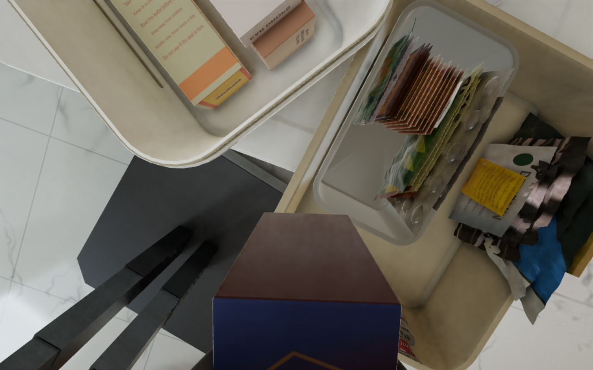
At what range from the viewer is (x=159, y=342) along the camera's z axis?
1461 millimetres

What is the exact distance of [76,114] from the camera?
52.51 inches

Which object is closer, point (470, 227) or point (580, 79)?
point (580, 79)

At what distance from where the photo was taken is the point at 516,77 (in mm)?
277

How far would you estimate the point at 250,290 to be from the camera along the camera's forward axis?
73 mm

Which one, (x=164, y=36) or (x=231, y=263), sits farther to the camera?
(x=231, y=263)

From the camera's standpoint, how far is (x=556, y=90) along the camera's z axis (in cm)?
26.9

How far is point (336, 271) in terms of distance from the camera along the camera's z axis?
0.278 ft

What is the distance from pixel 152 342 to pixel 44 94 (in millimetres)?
1054

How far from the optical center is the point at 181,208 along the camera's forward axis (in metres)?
1.128

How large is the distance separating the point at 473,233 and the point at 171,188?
982 mm

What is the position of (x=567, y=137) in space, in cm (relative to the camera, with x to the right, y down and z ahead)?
(20.4, -3.6, 26.8)

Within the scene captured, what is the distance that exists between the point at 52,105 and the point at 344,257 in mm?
1576

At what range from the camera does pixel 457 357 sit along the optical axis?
26.9 cm

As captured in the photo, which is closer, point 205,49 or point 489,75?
point 489,75

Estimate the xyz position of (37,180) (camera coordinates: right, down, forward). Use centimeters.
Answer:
(-99.9, -1.7, 137.4)

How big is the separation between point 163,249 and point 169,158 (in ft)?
2.661
